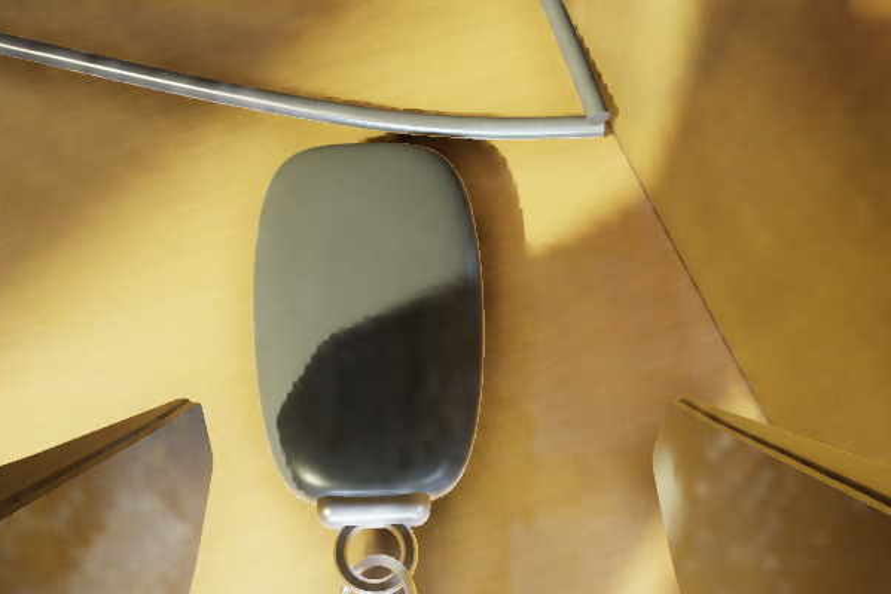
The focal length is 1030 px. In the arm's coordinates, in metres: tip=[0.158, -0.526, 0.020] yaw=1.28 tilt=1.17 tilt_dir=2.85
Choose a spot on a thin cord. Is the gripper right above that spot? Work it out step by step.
Thin cord: pixel (345, 118)
Spot straight below the gripper: (430, 459)
Gap right in the picture ≈ -0.013 m
Gap up in the picture ≈ 0.057 m
Picture right, in the arm's axes = (cos(yaw), sin(yaw)) = (cos(1.28), sin(1.28)) = (0.287, 0.958)
Picture up, in the arm's axes = (-sin(yaw), cos(yaw)) = (-0.958, 0.287)
Move = gap right · picture right + gap up · picture up = -0.013 · (0.287, 0.958) + 0.057 · (-0.958, 0.287) = (-0.058, 0.004) m
Target = tip + move = (0.158, -0.526) + (-0.058, 0.004) = (0.100, -0.522) m
Length of the move = √((-0.058)² + 0.004²) = 0.058 m
Lined up (within 0.02 m)? 0.058 ≥ 0.02, so no
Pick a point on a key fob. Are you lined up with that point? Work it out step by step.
Key fob: pixel (387, 389)
Spot straight below the gripper: (430, 459)
Gap right in the picture ≈ -0.006 m
Gap up in the picture ≈ 0.009 m
Picture right, in the arm's axes = (cos(yaw), sin(yaw)) = (cos(1.28), sin(1.28)) = (0.287, 0.958)
Picture up, in the arm's axes = (-sin(yaw), cos(yaw)) = (-0.958, 0.287)
Move = gap right · picture right + gap up · picture up = -0.006 · (0.287, 0.958) + 0.009 · (-0.958, 0.287) = (-0.010, -0.003) m
Target = tip + move = (0.158, -0.526) + (-0.010, -0.003) = (0.148, -0.529) m
Length of the move = √((-0.010)² + (-0.003)²) = 0.010 m
Lined up (within 0.02 m)? 0.010 < 0.02, so yes
